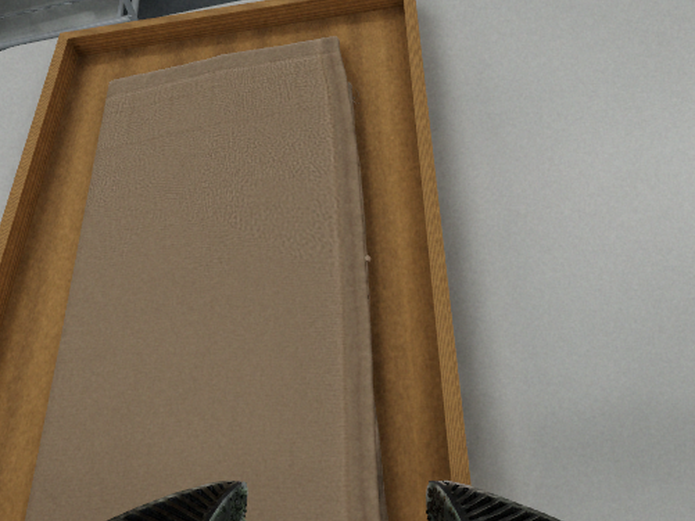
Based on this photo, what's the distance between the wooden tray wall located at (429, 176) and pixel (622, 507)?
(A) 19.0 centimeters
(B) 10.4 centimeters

A

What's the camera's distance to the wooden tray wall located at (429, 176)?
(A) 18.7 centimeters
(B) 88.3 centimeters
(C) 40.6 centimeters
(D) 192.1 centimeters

C

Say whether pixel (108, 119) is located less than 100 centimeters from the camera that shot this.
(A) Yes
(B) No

A

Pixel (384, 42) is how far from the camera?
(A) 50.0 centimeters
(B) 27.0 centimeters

A

